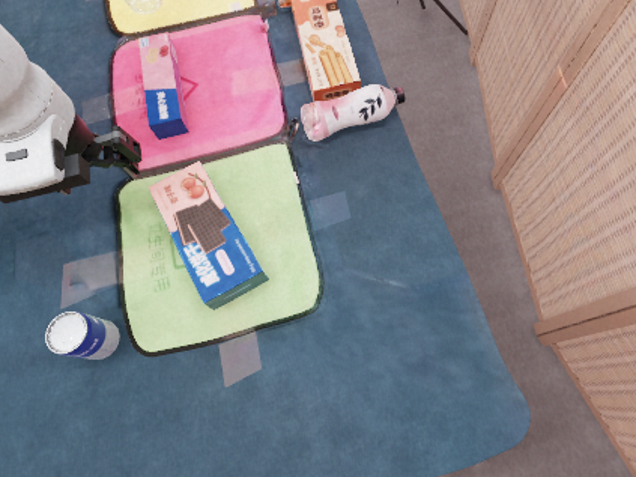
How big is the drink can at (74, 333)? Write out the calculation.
True span ≈ 10.0 cm
Endpoints: (46, 329), (118, 341)
Span in pixels = sqrt((118 - 46)^2 + (341 - 329)^2) = 73 px
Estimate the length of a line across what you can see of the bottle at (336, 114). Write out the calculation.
True span ≈ 16.8 cm
Endpoints: (303, 125), (396, 97)
Span in pixels = sqrt((396 - 303)^2 + (125 - 97)^2) = 97 px
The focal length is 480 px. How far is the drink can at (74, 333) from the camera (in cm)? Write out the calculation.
Distance from the camera = focal length * true span / span in pixels = 480 * 10.0 / 73 = 65.8 cm
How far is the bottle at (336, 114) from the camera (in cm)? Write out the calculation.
Distance from the camera = focal length * true span / span in pixels = 480 * 16.8 / 97 = 83.1 cm
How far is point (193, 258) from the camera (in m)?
0.708
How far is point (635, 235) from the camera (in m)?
0.906
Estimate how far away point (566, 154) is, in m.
1.118
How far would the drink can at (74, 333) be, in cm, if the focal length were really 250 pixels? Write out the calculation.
Distance from the camera = focal length * true span / span in pixels = 250 * 10.0 / 73 = 34.2 cm
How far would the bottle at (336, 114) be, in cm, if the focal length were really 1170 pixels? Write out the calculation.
Distance from the camera = focal length * true span / span in pixels = 1170 * 16.8 / 97 = 202.6 cm
